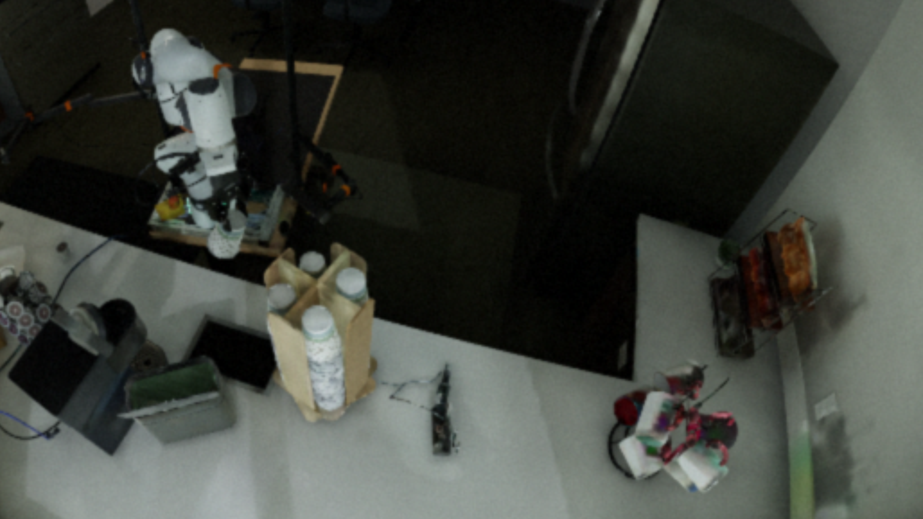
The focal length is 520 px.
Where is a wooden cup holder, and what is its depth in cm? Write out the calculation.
Location: (295, 361)
Endpoints: (273, 337), (371, 328)
Size in pixels = √((371 − 273)² + (337 − 328)²) = 98 px
Actual size ≈ 21.5 cm
Distance = focal length × actual size ÷ size in pixels = 520 × 21.5 ÷ 98 = 114.1 cm
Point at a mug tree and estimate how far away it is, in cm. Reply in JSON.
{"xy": [688, 462], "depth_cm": 105.1}
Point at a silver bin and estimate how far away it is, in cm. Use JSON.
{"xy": [194, 419], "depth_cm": 119.4}
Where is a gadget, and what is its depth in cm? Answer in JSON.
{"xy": [439, 431], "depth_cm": 129.3}
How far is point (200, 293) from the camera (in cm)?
157.0
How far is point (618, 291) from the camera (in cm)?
210.1
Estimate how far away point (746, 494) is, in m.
1.222
